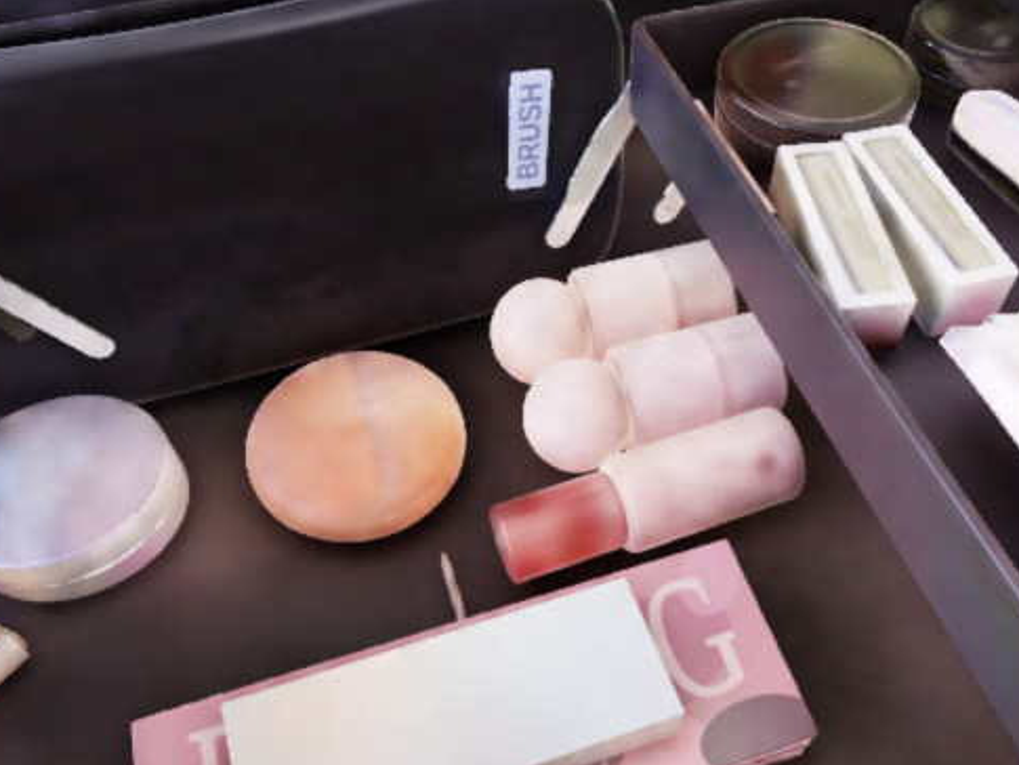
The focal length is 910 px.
<question>What's the minimum gripper opening that fits around the orange disc? (in cm)</question>
<answer>8</answer>
<question>Say the depth of the orange disc. (in cm)</question>
<answer>33</answer>
